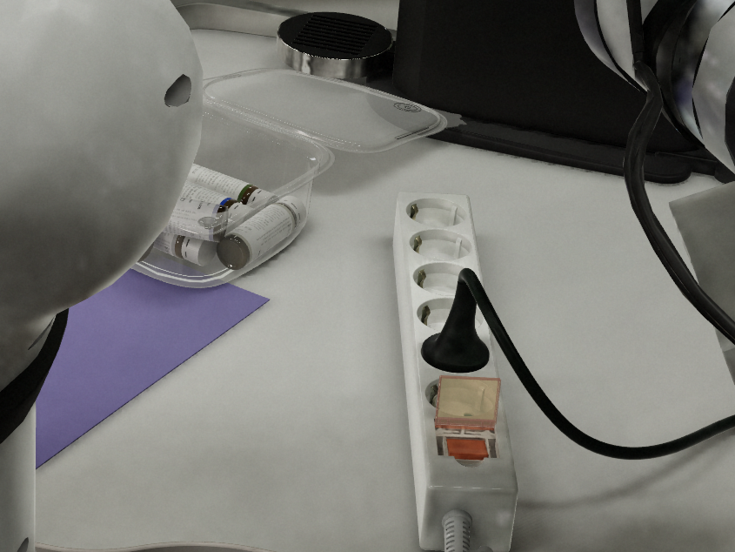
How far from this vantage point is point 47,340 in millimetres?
562

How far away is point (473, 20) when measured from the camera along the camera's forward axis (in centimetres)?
138.0

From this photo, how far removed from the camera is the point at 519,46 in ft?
4.529

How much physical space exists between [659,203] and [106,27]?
0.945 m

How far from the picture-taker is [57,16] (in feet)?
1.439

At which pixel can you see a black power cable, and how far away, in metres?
[466,278], 1.029 metres

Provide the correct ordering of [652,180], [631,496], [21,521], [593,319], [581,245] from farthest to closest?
[652,180] > [581,245] > [593,319] > [631,496] > [21,521]

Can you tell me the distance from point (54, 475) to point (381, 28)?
0.583 m

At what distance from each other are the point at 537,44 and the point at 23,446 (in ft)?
2.793

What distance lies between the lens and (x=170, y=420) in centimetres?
108.0

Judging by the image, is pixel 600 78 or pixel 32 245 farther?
pixel 600 78

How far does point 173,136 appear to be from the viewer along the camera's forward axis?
1.533 ft

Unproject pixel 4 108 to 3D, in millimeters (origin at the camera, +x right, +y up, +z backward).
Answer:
(-82, 38, -432)

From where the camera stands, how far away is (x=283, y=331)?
1170mm

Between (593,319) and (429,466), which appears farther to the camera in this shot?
(593,319)

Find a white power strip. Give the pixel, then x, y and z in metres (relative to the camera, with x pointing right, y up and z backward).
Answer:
[478, 505], at (0.057, -0.117, -0.979)

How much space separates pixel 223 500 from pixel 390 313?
0.720ft

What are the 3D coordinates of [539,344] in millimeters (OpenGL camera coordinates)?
(106, -42, -1180)

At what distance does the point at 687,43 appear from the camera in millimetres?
764
